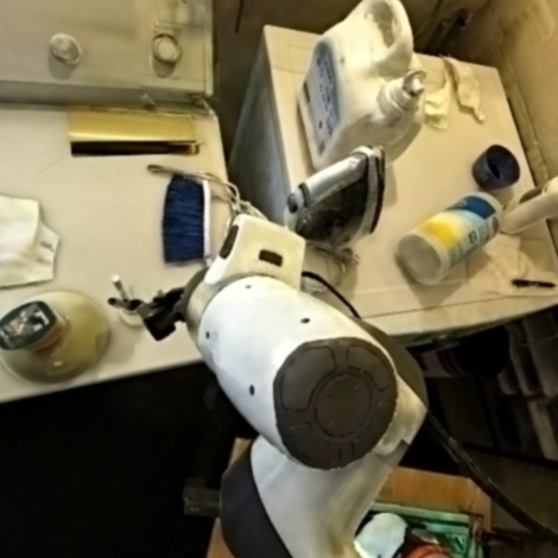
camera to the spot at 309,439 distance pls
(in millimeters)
179mm
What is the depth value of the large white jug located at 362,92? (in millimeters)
568mm
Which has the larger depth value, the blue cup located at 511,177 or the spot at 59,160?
The blue cup located at 511,177
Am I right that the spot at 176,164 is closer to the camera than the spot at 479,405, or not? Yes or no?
Yes
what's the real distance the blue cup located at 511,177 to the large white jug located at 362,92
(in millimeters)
515mm
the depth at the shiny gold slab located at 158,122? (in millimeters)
749mm
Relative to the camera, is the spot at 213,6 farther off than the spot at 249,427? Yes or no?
No
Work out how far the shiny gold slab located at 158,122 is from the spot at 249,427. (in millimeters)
1230mm
